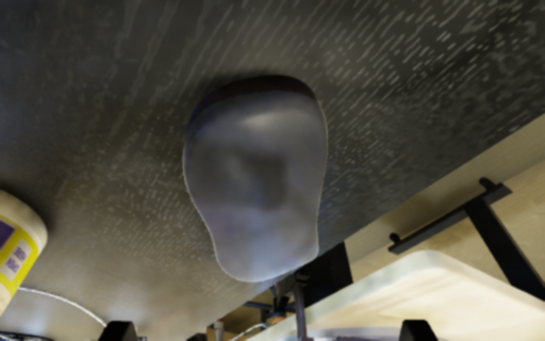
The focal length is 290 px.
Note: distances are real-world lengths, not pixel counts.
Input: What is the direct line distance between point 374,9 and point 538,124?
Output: 133.1cm
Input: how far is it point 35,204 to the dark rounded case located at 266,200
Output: 19.1cm
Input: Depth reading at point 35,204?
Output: 22.2cm
